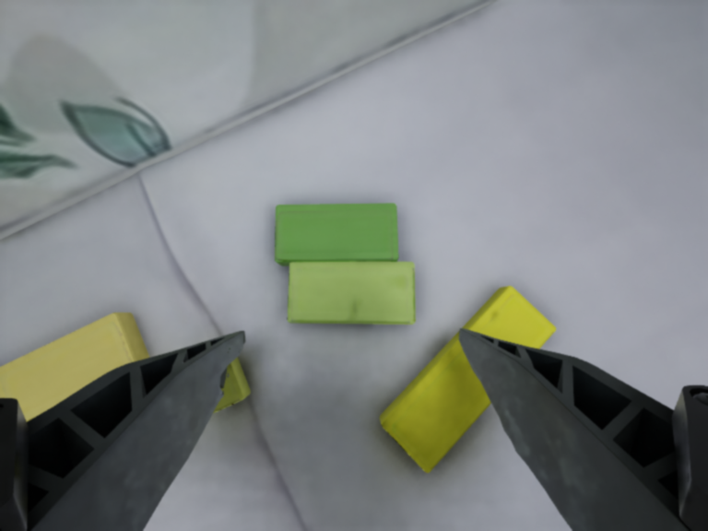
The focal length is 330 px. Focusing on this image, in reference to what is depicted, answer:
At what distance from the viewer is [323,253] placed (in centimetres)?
15.8

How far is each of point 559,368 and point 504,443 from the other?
0.099m

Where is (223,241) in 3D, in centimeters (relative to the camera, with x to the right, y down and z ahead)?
(-6.9, -1.3, 17.2)

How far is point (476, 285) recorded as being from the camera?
6.71 inches

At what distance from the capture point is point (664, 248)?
0.572 feet

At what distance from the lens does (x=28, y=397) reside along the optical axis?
147mm

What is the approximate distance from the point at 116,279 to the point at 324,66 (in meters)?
0.156

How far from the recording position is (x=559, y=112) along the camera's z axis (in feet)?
0.609

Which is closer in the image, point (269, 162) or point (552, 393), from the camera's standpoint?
point (552, 393)

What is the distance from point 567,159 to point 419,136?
83 mm

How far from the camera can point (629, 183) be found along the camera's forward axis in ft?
0.589

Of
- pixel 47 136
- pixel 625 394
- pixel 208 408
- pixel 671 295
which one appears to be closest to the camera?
pixel 625 394

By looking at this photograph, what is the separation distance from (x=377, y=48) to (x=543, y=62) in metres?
0.097

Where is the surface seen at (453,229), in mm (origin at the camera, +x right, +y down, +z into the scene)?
(53, -20, 175)

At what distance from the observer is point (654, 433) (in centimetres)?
6.3

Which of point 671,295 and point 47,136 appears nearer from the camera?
point 47,136

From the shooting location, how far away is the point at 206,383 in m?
0.090
